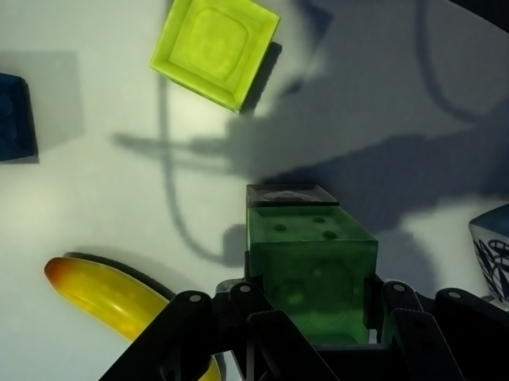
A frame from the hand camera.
Input: How far must the jaws travel forward to reach the level of the yellow-green block at pixel x=239, y=34?
(a) 1 cm (b) 6 cm (c) 13 cm (d) 3 cm
Output: d
Input: Determine the axial distance between the fingertips and the yellow banana at pixel x=97, y=294.
(a) 5 cm (b) 3 cm (c) 2 cm (d) 1 cm
Output: a
Input: What translation, sideways and vertical only, points the jaws at the yellow-green block at pixel x=239, y=34?
(a) right by 3 cm, up by 12 cm (b) left by 3 cm, up by 12 cm (c) right by 3 cm, down by 12 cm (d) left by 3 cm, down by 12 cm
Output: b
Input: How far must the end effector travel sideways and vertically to aim directly at the yellow banana at pixel x=97, y=294?
(a) right by 13 cm, down by 4 cm (b) left by 13 cm, up by 4 cm (c) left by 13 cm, down by 4 cm (d) right by 13 cm, up by 4 cm
Output: c
